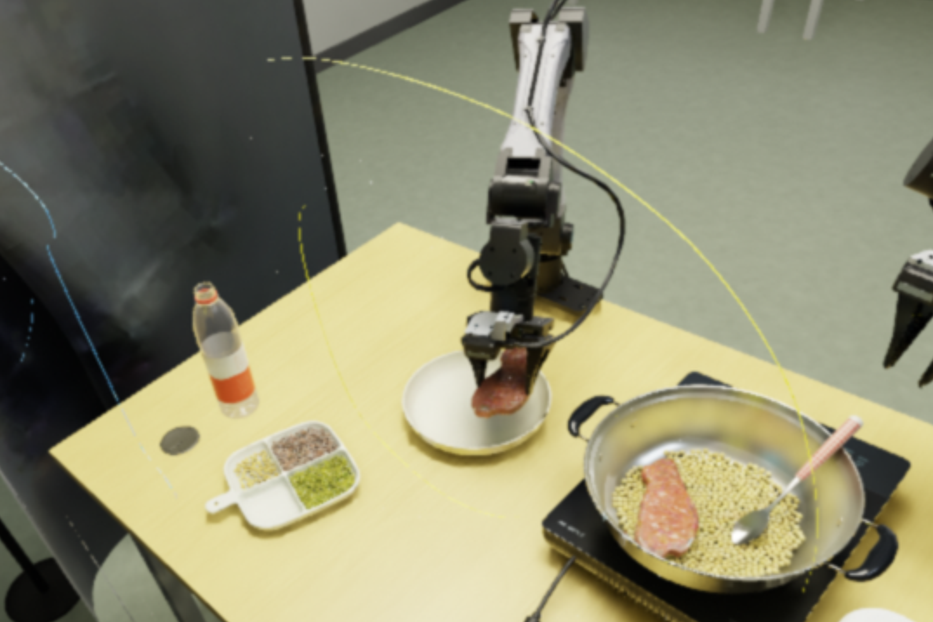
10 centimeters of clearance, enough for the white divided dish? no
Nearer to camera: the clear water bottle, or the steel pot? The steel pot is in front.
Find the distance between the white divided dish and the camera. The depth is 108.3 centimeters.
